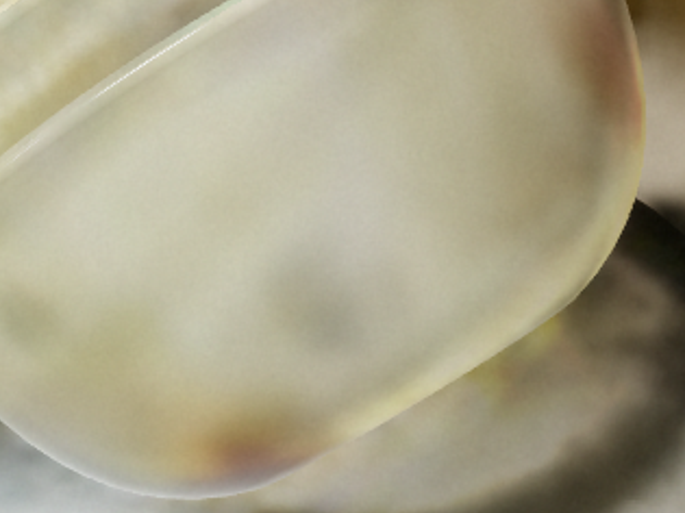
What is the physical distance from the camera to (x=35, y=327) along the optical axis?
0.165 m

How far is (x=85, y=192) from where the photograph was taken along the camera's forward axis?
6.12 inches

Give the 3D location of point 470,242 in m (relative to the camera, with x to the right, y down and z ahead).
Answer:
(0.014, -0.002, 0.163)

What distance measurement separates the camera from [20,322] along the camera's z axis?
16.6 cm

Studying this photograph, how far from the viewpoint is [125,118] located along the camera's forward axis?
0.496 feet

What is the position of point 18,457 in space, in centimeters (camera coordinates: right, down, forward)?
(-5.3, 3.3, 23.3)

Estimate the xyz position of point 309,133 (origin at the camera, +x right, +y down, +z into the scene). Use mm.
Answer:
(-4, -13, 154)

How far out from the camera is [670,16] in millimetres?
205

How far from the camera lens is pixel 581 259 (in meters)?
0.180

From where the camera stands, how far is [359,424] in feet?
0.575

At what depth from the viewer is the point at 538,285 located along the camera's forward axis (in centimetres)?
17.4

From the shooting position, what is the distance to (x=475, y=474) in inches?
9.10
